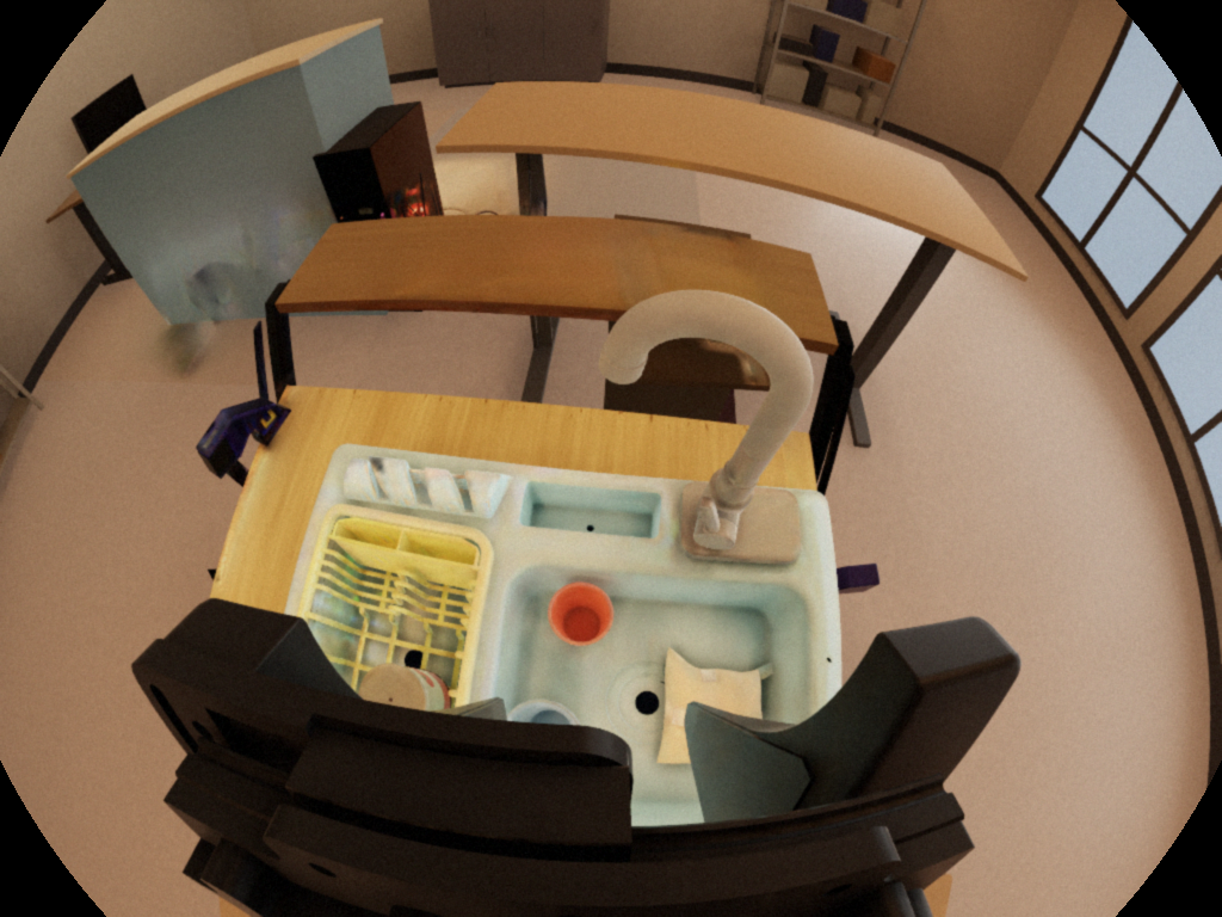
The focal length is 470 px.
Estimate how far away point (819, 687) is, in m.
0.264
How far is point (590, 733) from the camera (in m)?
0.035
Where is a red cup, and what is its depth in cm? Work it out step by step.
Location: (581, 610)
Endpoints: (557, 591), (603, 636)
Size in pixels = √((603 − 557)² + (636 − 591)²) = 64 px
Real size ≈ 4.2 cm
Distance = focal length × real size ÷ size in pixels = 470 × 4.2 ÷ 64 = 30.8 cm
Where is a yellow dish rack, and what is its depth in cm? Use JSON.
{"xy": [368, 546], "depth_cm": 28.8}
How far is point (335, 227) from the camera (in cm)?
47.9
